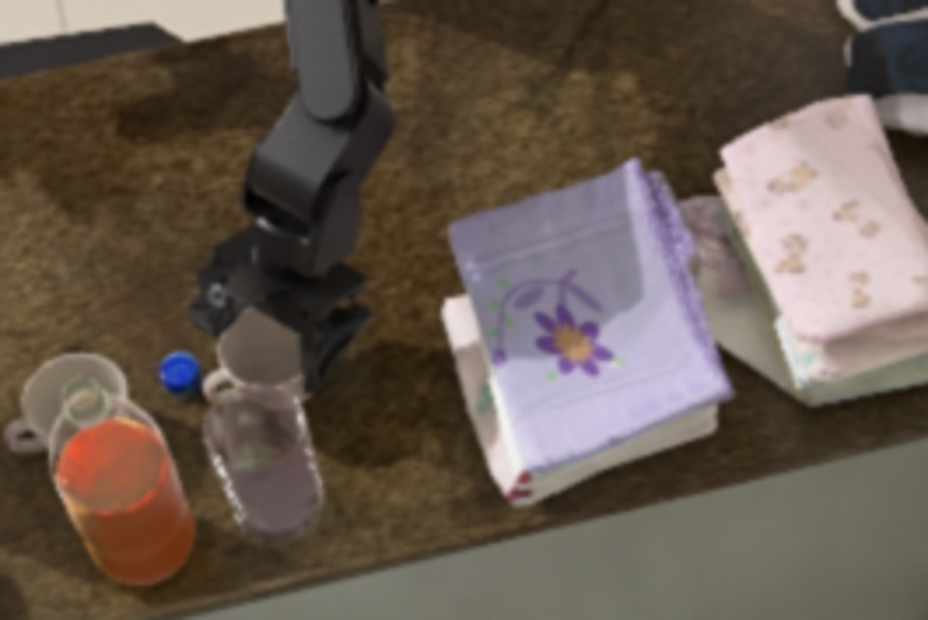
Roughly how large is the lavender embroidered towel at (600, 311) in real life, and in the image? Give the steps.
True size ≈ 16.9 cm
Opposite edges: (487, 350), (696, 279)
Size in the image = √((696 − 487)² + (350 − 279)²) = 221 px
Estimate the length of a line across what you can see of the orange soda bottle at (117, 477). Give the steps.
True size ≈ 8.0 cm
Opposite edges: (66, 504), (167, 453)
Size in the image = √((167 − 66)² + (504 − 453)²) = 113 px
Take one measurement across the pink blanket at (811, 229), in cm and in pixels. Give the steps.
True size ≈ 12.7 cm
Opposite edges: (756, 251), (906, 192)
Size in the image = √((906 − 756)² + (251 − 192)²) = 161 px
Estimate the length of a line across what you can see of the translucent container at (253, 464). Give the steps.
True size ≈ 7.1 cm
Opposite edges: (220, 479), (313, 448)
Size in the image = √((313 − 220)² + (479 − 448)²) = 98 px
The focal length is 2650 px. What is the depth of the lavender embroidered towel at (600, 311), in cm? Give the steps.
Distance = focal length × true size ÷ size in the image = 2650 × 16.9 ÷ 221 = 202.6 cm
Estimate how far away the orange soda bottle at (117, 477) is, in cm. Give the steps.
Distance = focal length × true size ÷ size in the image = 2650 × 8.0 ÷ 113 = 187.6 cm
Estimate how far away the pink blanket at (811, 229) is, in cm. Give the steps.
Distance = focal length × true size ÷ size in the image = 2650 × 12.7 ÷ 161 = 209.0 cm
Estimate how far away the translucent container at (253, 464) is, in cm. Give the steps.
Distance = focal length × true size ÷ size in the image = 2650 × 7.1 ÷ 98 = 192.0 cm
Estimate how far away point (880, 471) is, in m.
2.513
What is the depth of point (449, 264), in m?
2.165
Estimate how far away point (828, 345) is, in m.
2.016
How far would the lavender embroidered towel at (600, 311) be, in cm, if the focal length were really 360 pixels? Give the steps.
Distance = focal length × true size ÷ size in the image = 360 × 16.9 ÷ 221 = 27.5 cm
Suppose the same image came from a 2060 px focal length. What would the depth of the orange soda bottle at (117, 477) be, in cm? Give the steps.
Distance = focal length × true size ÷ size in the image = 2060 × 8.0 ÷ 113 = 145.8 cm
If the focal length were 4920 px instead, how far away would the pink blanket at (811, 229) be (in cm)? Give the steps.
Distance = focal length × true size ÷ size in the image = 4920 × 12.7 ÷ 161 = 388.1 cm
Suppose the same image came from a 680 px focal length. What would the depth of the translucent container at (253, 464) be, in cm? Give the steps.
Distance = focal length × true size ÷ size in the image = 680 × 7.1 ÷ 98 = 49.3 cm
